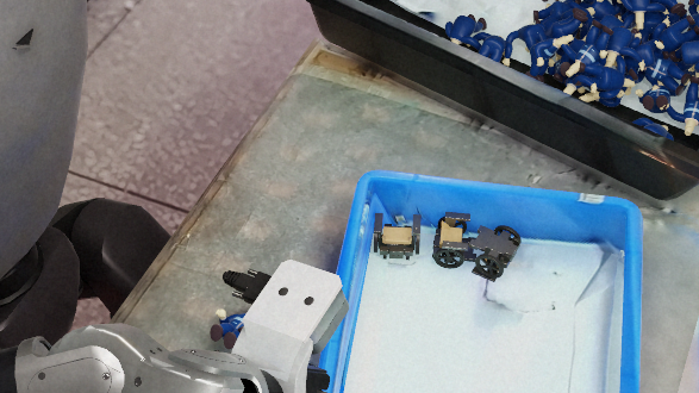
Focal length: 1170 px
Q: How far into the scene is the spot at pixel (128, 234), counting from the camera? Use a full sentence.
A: From the lens, the spot at pixel (128, 234) is about 115.5 centimeters away.
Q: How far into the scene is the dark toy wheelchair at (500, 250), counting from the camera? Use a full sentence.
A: From the lens, the dark toy wheelchair at (500, 250) is about 100.1 centimeters away.
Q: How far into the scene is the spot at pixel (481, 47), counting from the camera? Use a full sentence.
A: From the lens, the spot at pixel (481, 47) is about 118.7 centimeters away.
